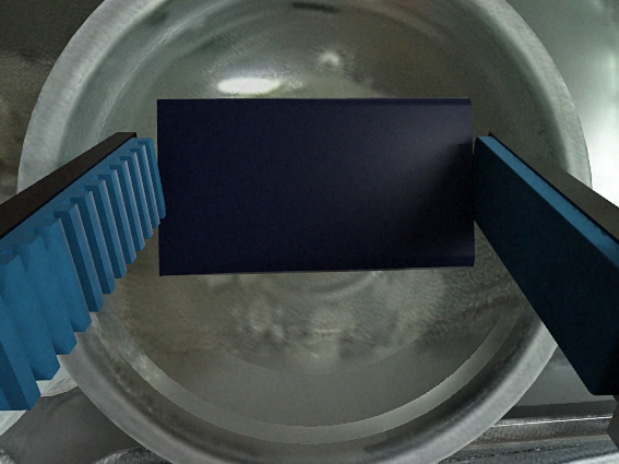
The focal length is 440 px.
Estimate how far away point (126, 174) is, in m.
0.07
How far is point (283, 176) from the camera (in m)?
0.09
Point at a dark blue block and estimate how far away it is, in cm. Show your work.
Position in the image: (216, 156)
Opposite edges: (314, 98), (316, 272)
Span in the image = √((316 − 314)² + (272 − 98)²) = 174 px
Physical span ≈ 3.5 cm
Depth = focal length × physical span ÷ span in the image = 440 × 3.5 ÷ 174 = 8.9 cm
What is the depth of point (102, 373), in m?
0.15
